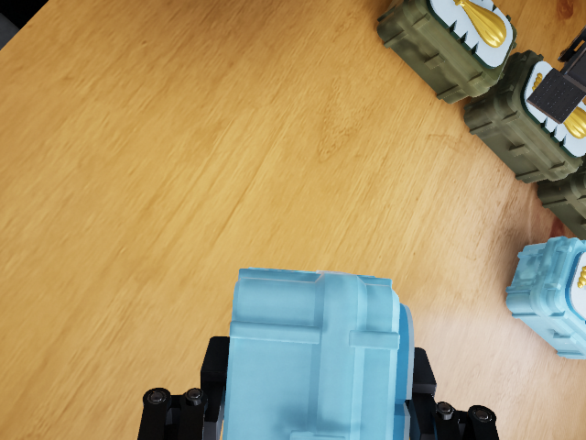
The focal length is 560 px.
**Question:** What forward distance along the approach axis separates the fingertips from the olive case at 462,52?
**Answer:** 28.5 centimeters or so.

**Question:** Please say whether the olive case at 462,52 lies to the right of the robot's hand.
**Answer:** Yes.

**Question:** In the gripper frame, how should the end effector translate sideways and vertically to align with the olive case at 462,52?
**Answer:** It's 11.1 centimeters right and 5.2 centimeters up in the gripper's frame.

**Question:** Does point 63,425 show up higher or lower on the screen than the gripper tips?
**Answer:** In the frame, point 63,425 appears lower than the gripper tips.

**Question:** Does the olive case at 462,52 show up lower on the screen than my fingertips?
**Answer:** No.

